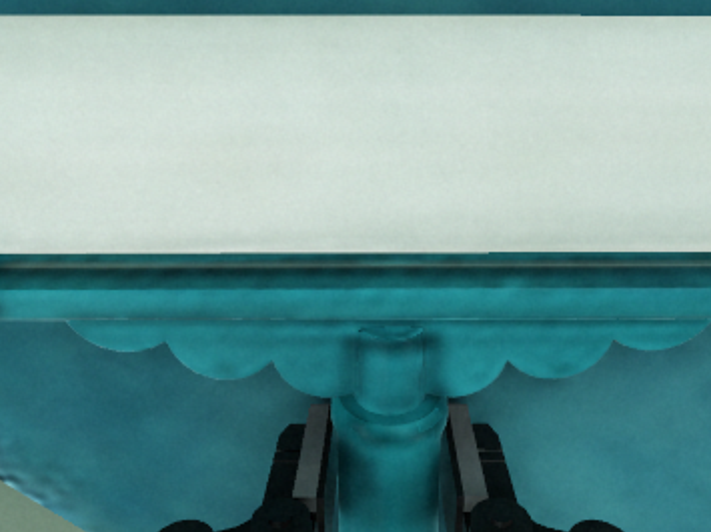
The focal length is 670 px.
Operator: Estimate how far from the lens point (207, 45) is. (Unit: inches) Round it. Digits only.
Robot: 4
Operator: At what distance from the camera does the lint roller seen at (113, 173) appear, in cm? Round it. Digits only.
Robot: 11
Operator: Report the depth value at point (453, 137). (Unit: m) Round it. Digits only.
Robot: 0.11
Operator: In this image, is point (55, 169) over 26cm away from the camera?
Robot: No
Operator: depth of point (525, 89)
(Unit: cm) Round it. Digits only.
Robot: 11
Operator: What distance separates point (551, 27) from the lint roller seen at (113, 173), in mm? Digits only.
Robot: 77
